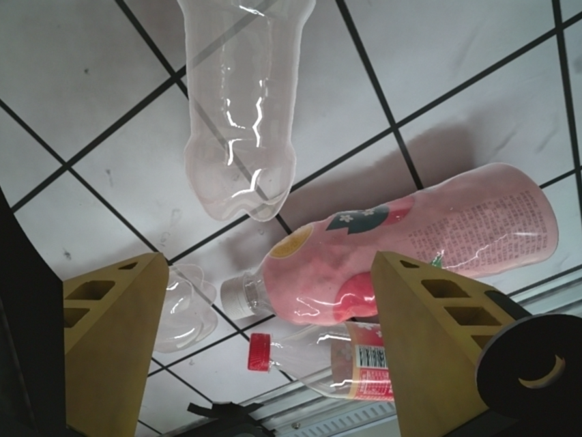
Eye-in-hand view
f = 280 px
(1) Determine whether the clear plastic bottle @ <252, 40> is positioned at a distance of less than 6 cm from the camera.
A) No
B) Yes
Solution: A
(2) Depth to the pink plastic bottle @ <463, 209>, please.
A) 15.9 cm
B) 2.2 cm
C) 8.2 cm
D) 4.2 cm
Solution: A
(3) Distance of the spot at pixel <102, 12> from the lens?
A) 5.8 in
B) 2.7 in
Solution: A
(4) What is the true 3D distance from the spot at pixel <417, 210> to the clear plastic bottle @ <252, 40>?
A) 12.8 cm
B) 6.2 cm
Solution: A
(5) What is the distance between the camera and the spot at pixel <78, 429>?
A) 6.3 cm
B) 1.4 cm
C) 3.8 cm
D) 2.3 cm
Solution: A
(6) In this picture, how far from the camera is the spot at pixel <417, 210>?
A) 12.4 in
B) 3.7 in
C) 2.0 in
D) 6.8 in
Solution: D
